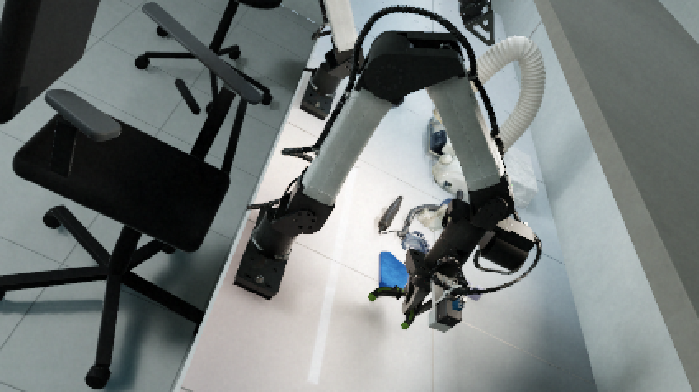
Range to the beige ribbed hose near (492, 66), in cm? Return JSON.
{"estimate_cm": 156}

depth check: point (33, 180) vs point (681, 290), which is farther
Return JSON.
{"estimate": "point (33, 180)"}

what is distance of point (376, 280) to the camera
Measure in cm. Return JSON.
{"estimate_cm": 121}

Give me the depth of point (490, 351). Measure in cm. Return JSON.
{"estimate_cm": 121}

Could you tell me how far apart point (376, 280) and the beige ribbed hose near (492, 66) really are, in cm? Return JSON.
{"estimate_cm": 64}

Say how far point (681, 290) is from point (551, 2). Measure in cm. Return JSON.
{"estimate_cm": 66}

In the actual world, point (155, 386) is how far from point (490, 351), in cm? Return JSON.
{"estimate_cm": 91}

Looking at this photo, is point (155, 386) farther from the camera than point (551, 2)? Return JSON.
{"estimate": true}

